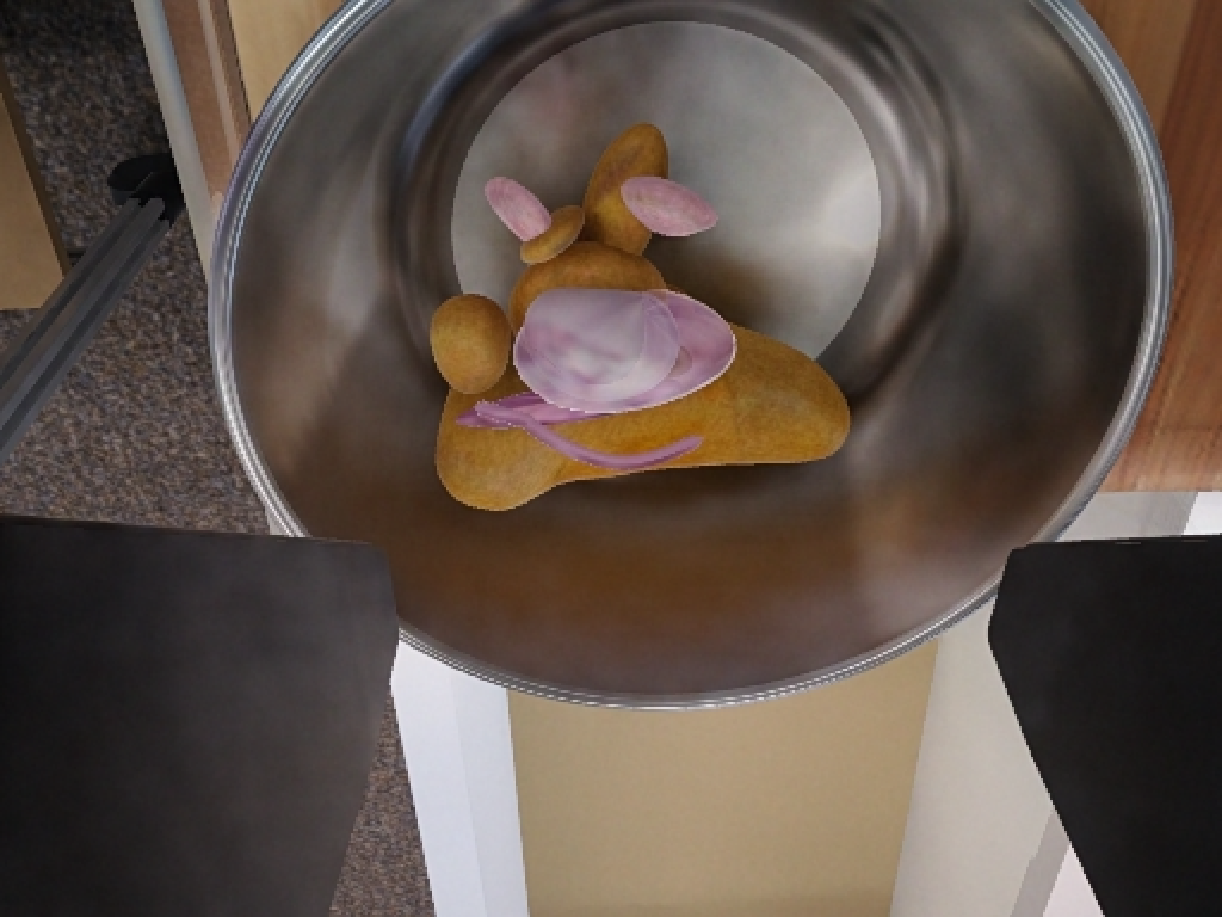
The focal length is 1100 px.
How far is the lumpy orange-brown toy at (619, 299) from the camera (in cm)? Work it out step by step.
True size ≈ 4.1 cm
Opposite edges: (598, 162), (647, 469)
Apparent size = √((647 - 598)² + (469 - 162)²) = 311 px
Depth = focal length × true size / apparent size = 1100 × 4.1 / 311 = 14.5 cm
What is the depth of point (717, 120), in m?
0.163
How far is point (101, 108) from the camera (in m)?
0.683
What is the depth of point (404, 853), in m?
1.136
